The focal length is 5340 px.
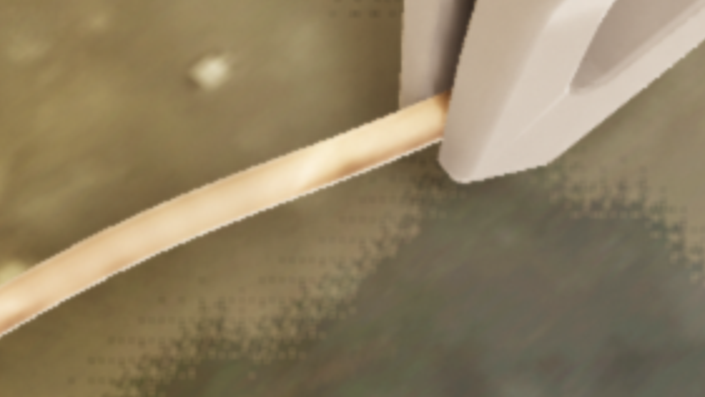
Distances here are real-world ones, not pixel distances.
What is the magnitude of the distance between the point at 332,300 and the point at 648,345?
3.3 cm

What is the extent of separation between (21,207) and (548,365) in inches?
2.20

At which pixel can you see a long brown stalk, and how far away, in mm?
[166,219], 519 mm

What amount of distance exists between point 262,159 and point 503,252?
1.05 inches

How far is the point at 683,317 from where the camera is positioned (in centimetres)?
54.6

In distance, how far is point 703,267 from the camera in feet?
1.80

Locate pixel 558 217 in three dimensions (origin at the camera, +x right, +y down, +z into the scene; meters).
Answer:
(0.021, 0.002, 0.551)

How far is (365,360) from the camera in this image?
0.54 metres

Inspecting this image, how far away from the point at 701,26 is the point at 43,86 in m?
0.07

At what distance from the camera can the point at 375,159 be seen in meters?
0.53

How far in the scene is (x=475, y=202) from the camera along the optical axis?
0.55 meters

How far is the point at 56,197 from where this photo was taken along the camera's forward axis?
545mm

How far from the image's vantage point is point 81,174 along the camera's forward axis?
0.55m

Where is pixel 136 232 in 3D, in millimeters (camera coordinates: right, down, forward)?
(-21, 3, 517)

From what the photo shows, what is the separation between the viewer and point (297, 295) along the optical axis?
54.1 cm
